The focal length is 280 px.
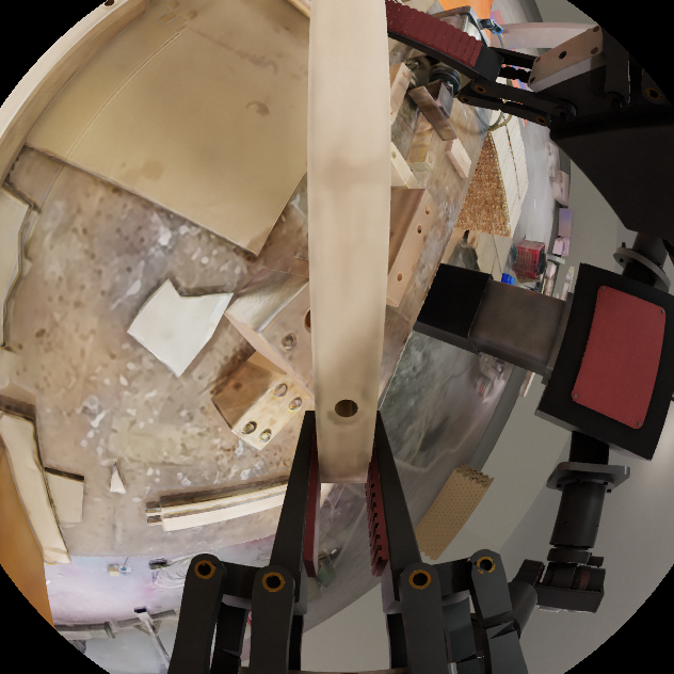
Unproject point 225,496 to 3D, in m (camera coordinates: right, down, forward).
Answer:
(-0.143, 0.205, 0.300)

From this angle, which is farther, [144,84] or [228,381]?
[228,381]

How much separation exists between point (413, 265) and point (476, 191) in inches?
53.41

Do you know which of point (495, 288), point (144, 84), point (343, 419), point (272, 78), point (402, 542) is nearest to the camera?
point (402, 542)

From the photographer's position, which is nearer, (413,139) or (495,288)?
(413,139)

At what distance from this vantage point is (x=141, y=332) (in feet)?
0.616

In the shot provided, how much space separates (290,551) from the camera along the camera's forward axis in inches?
2.53

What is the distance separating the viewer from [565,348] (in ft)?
1.289

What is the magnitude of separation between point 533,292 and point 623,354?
227mm

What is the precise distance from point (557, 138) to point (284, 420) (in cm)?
30.7

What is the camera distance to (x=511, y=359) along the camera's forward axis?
0.538m

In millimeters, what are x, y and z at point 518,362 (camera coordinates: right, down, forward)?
(394, 55, 519)

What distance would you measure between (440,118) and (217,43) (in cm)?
28.6

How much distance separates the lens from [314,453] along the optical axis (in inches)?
4.05

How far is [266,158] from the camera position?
212 mm

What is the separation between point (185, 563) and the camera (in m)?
1.113

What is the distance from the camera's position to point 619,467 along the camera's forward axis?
0.261 meters

